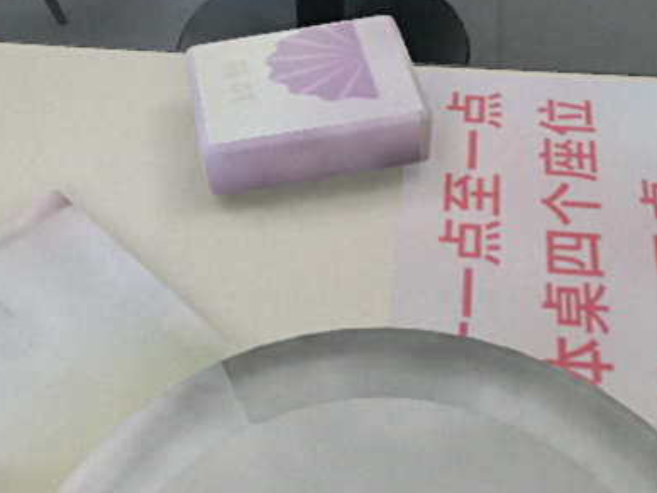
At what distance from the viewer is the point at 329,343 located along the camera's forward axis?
5.08 inches

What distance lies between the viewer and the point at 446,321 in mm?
282

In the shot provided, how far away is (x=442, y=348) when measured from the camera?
12.8 centimetres

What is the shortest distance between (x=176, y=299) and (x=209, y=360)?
0.025 meters

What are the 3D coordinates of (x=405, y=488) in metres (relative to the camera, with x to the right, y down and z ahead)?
(0.009, 0.029, 0.117)

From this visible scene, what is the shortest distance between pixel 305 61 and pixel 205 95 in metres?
0.035

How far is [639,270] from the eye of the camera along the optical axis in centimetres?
29.3

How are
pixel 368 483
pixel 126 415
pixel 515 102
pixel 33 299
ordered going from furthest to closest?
1. pixel 515 102
2. pixel 33 299
3. pixel 126 415
4. pixel 368 483

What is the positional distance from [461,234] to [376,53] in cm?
6.6

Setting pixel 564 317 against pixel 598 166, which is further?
pixel 598 166

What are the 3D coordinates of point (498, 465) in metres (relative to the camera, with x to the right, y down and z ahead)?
(0.020, 0.026, 0.119)

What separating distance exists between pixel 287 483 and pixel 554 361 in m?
0.169

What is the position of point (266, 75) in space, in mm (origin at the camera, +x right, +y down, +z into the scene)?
(-20, -55, 317)

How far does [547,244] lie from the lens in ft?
0.983

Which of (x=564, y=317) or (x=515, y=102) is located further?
(x=515, y=102)

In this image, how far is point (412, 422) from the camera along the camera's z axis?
0.123m

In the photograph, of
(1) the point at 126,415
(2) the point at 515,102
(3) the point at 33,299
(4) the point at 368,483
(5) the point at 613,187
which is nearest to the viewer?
(4) the point at 368,483

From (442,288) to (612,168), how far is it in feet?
0.245

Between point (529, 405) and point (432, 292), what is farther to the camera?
point (432, 292)

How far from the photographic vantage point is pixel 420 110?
302mm

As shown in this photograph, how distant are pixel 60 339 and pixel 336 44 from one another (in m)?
0.131

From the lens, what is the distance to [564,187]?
0.315 meters

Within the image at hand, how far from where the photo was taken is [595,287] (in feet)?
0.948
